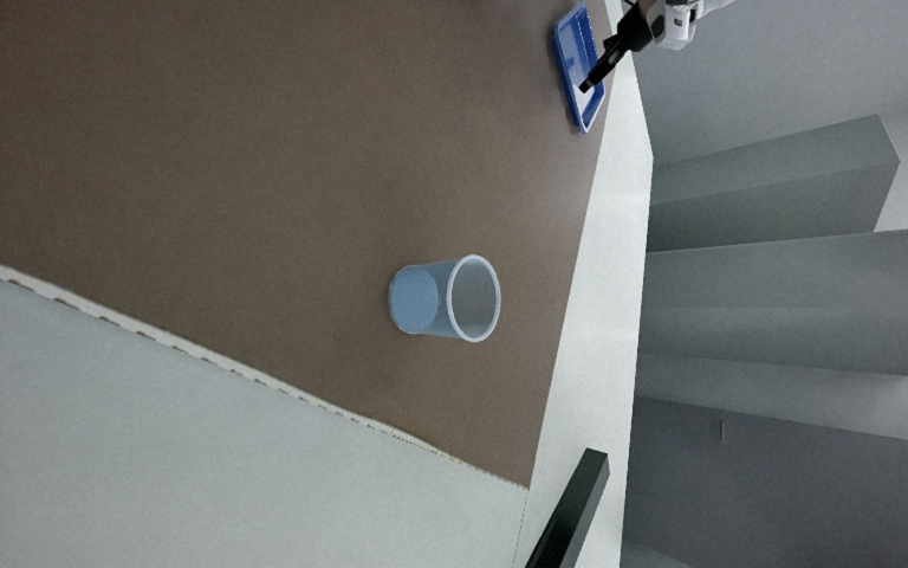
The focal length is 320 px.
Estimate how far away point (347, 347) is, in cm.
31.7
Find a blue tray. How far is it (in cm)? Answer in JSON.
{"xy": [568, 36], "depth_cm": 84.4}
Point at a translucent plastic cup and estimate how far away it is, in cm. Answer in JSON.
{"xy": [469, 286], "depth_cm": 38.3}
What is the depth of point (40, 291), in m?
0.176
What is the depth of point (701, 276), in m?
1.938
